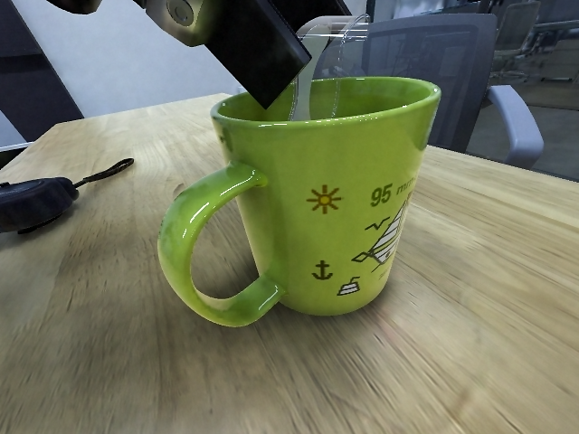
- measured distance the black tape measure at x=42, y=193 to the spot at x=458, y=218 (metres): 0.34
- measured depth of the black tape measure at x=42, y=193 (metres): 0.19
- extra depth of the spot at x=116, y=287 over the spot at x=325, y=364 (metres): 0.04
- nearer to lens (the spot at x=458, y=218 / the spot at x=363, y=230): spot at x=363, y=230
- 3D dist the green mug at x=308, y=173 to the spot at x=92, y=87 (metres): 1.87
